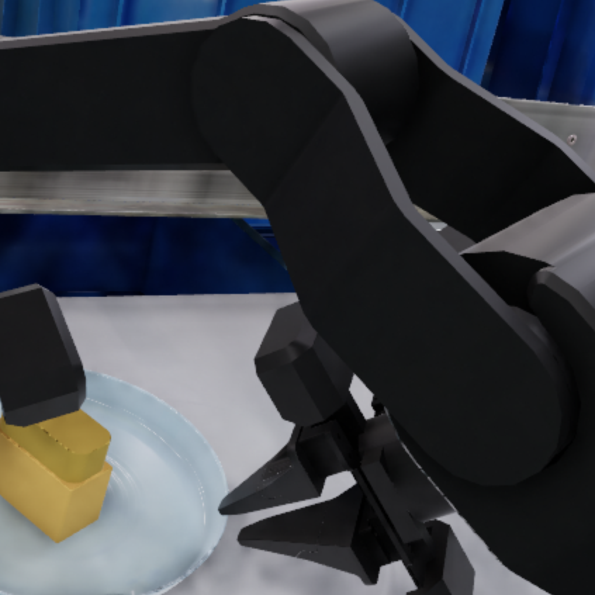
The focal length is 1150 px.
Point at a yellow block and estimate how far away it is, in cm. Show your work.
Location: (27, 470)
Endpoints: (13, 506), (90, 416)
Size in the image = √((90 - 13)² + (506 - 416)²) = 118 px
Actual size ≈ 6.5 cm
Distance = focal length · actual size / size in the image = 1150 · 6.5 / 118 = 63.3 cm
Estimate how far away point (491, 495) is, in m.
0.240
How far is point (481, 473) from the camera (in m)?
0.231
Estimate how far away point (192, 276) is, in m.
1.269
